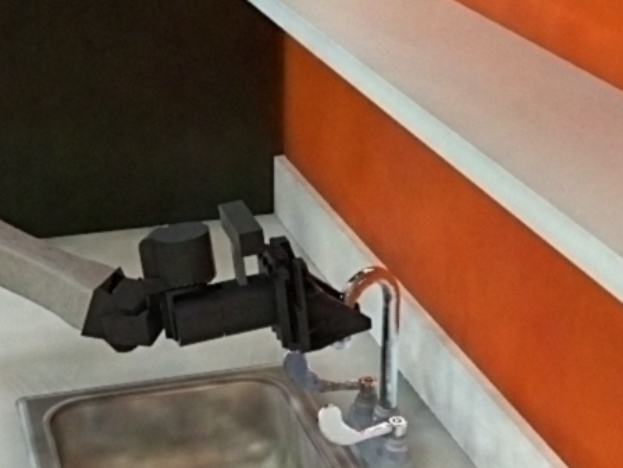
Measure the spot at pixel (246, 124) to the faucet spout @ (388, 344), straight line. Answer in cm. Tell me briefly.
About 77 centimeters.
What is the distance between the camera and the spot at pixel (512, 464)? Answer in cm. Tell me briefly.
Depth: 143 centimeters.
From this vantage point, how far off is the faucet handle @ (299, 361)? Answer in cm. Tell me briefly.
Estimated at 156 centimeters.
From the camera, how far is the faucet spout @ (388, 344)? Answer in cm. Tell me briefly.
150 centimeters.
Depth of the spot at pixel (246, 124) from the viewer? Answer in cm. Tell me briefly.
I'd estimate 218 centimeters.
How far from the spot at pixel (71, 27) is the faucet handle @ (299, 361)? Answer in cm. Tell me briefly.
Approximately 75 centimeters.
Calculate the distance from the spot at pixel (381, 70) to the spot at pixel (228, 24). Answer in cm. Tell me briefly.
Around 96 centimeters, point to point.
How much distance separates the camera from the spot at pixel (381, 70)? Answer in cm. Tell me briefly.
That's 119 centimeters.
